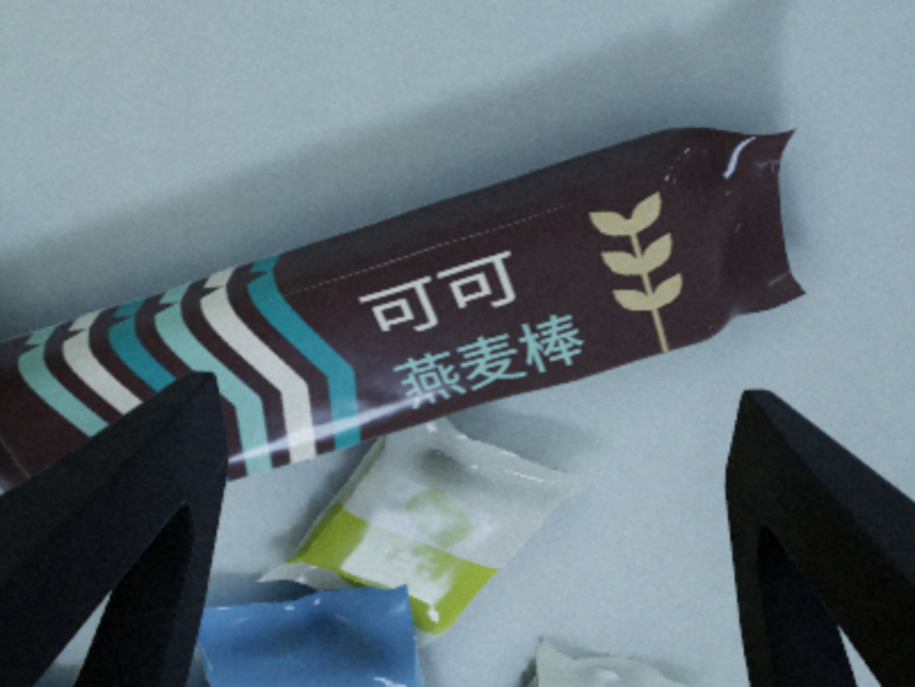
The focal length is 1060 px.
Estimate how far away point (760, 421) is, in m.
0.106
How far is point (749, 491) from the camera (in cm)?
11.0
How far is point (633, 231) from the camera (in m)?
0.155
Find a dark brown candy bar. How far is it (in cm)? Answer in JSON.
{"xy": [286, 354], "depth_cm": 16.4}
